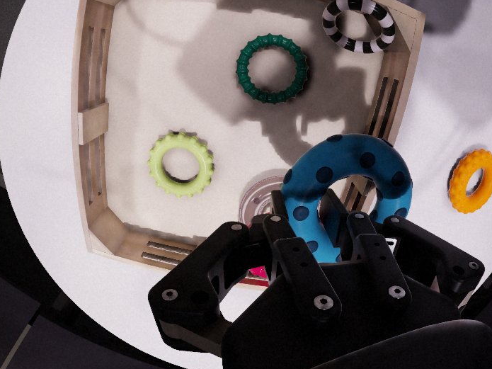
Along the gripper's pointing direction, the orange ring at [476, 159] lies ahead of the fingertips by 0.065 meters.
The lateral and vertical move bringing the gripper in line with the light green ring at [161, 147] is 0.116 meters left and 0.016 meters up.
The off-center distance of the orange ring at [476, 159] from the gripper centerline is 0.235 meters right.
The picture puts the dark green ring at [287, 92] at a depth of 0.217 meters.
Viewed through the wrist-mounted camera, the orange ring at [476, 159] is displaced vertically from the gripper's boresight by 0.013 meters up.
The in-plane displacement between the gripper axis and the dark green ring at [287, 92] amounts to 0.000 meters left and 0.066 meters up.
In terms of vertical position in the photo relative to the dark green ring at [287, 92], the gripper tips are further down.
